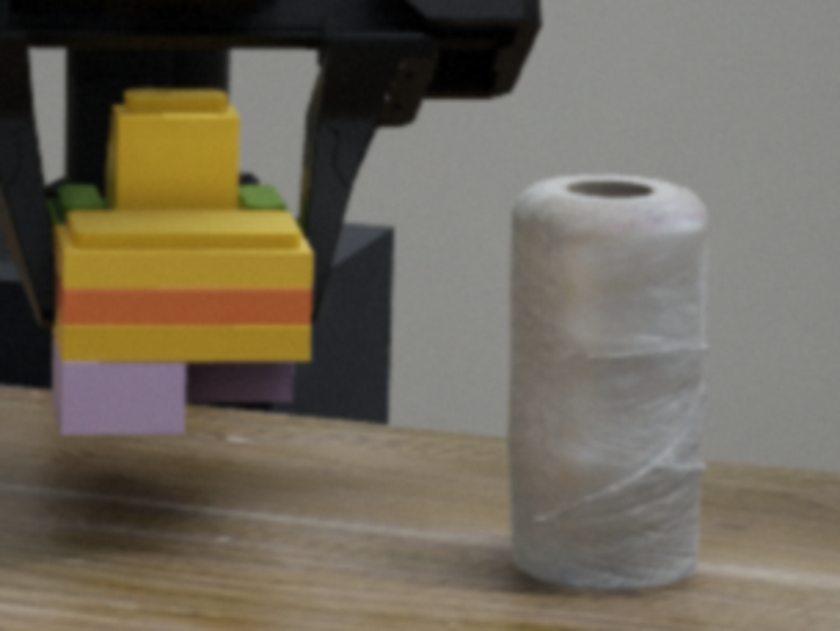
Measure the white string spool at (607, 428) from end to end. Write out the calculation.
True span ~ 10.6 cm
Opposite edges: (605, 589), (612, 176)
Span in the image = sqrt((612 - 605)**2 + (589 - 176)**2) = 413 px
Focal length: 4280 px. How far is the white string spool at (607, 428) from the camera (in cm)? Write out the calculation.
Depth = focal length * true span / span in the image = 4280 * 10.6 / 413 = 109.8 cm
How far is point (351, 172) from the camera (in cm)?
111.6
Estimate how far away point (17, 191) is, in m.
1.11
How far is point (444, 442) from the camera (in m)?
1.23
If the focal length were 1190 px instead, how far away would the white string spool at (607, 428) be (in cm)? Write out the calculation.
Depth = focal length * true span / span in the image = 1190 * 10.6 / 413 = 30.5 cm
